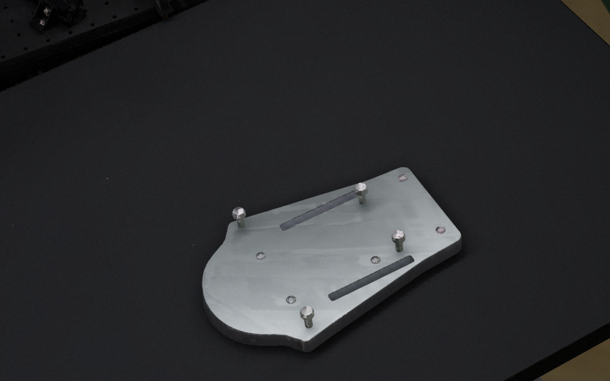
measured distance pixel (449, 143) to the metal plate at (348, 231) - 0.18 m
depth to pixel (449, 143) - 1.72 m
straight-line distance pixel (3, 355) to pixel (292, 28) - 0.57 m
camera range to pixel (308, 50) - 1.84 m
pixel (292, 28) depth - 1.87 m
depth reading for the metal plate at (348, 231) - 1.62 m
